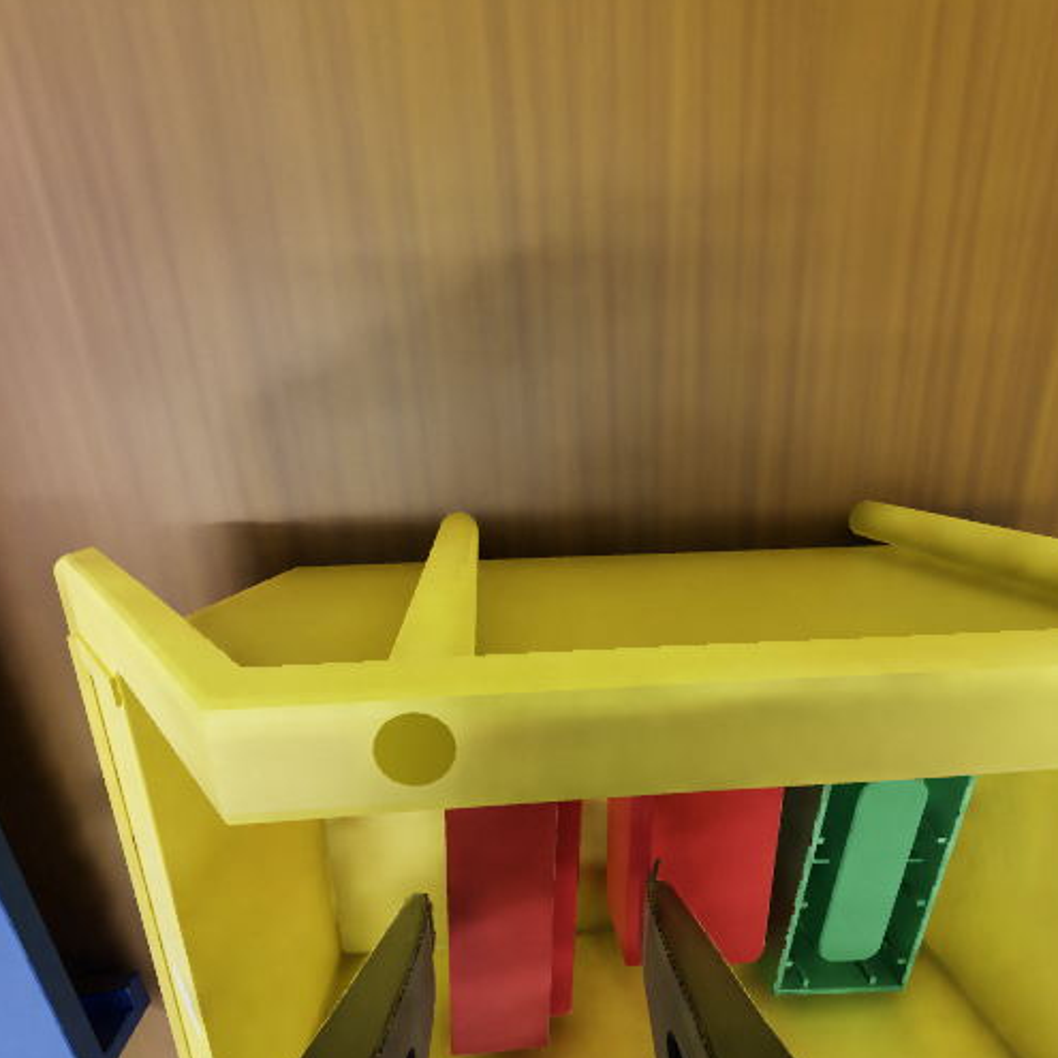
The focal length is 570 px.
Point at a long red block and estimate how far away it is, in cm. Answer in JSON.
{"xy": [520, 868], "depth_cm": 9.7}
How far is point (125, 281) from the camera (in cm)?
9.6
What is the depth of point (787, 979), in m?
0.12
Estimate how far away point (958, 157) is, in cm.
10.3
